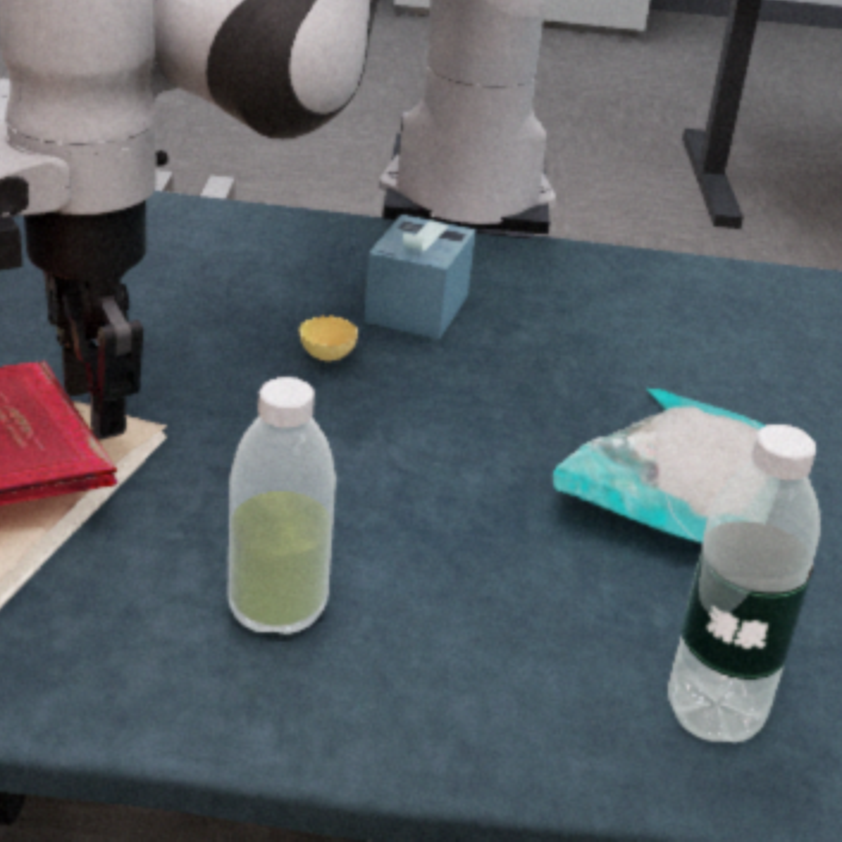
> how wide the clear water bottle seen at (757, 568) is?
5.8 centimetres
> To grasp the translucent bottle seen at (296, 497), what opening width is needed?
5.9 centimetres
> How far is the translucent bottle seen at (296, 497) away from the blue box seen at (413, 299)?
38.2 centimetres
> Work out which of the clear water bottle seen at (757, 568) and the blue box seen at (413, 299) is closer to the camera.
the clear water bottle
> Depth reading at the translucent bottle seen at (296, 497)?
71.1 centimetres
